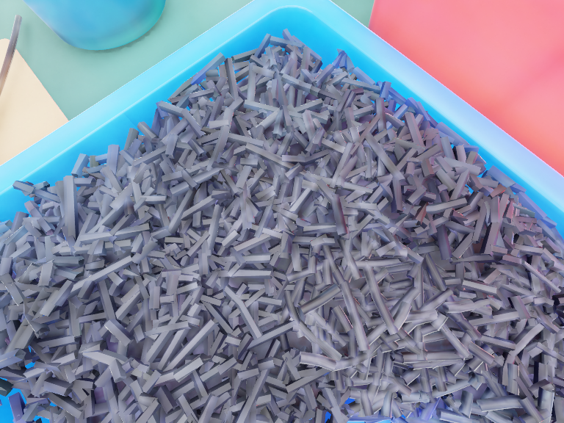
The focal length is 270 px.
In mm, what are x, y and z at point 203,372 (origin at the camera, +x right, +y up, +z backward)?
(-22, -44, -76)

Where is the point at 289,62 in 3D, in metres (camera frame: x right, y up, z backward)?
(0.003, 0.054, -0.100)

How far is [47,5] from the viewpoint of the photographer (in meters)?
0.115

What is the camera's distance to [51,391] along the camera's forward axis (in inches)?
2.85

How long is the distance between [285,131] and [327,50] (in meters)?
0.044

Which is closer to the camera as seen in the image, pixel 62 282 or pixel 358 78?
pixel 62 282

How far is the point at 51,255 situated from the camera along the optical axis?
0.268ft

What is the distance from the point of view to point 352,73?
4.08 inches

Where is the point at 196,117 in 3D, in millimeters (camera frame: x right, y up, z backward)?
(-28, 31, -91)

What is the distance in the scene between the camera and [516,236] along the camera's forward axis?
8.4 cm

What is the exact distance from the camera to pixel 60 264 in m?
0.081

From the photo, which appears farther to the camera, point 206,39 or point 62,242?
point 206,39

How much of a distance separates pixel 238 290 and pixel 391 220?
51mm

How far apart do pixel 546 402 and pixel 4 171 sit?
0.171 m

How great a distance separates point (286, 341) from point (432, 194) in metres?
0.063

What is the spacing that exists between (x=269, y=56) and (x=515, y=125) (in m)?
0.093

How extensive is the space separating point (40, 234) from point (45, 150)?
28 mm

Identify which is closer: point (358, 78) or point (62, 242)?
point (62, 242)

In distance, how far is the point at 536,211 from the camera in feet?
0.274

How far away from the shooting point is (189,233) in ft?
0.276

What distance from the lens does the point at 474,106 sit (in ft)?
0.355
